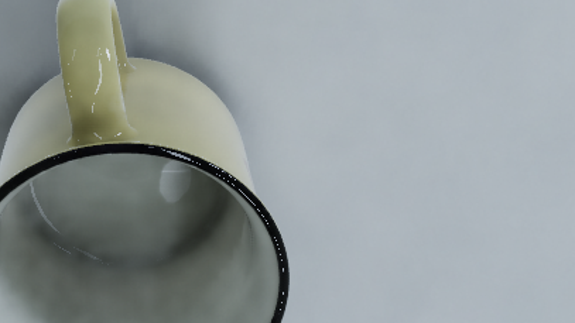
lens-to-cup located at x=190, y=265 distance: 13.5 in.
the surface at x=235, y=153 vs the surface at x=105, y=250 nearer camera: The surface at x=235, y=153.
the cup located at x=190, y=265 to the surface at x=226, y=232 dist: 0.8 in.
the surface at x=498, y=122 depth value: 14.2 in.
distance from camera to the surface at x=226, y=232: 13.3 in.
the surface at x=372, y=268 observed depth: 15.1 in.
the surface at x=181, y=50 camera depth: 13.0 in.
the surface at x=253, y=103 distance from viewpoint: 13.5 in.
